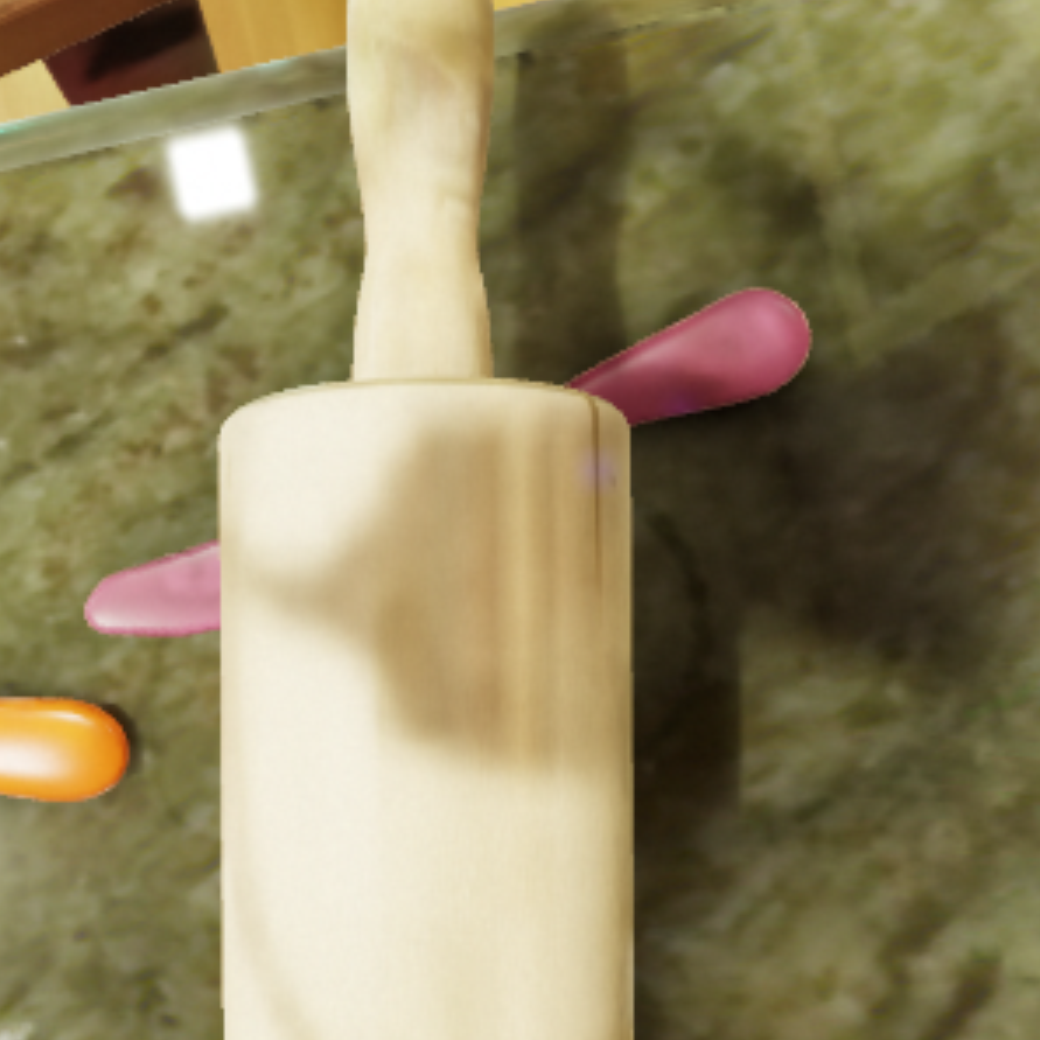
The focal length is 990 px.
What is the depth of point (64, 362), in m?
0.221
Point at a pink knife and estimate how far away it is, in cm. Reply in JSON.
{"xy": [684, 372], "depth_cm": 21.4}
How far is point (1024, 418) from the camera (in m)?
0.222
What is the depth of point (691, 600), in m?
0.221
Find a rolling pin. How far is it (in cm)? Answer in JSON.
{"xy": [481, 1013], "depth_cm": 12.6}
